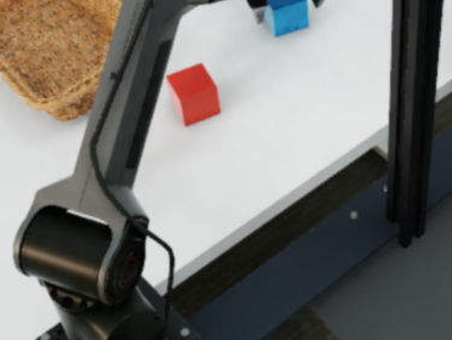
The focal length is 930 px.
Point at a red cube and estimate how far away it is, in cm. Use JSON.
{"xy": [204, 105], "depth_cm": 115.7}
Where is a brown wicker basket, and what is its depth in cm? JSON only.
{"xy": [102, 18], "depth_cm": 127.6}
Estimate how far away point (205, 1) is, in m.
0.80
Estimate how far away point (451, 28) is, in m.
1.28
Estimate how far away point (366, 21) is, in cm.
129.4
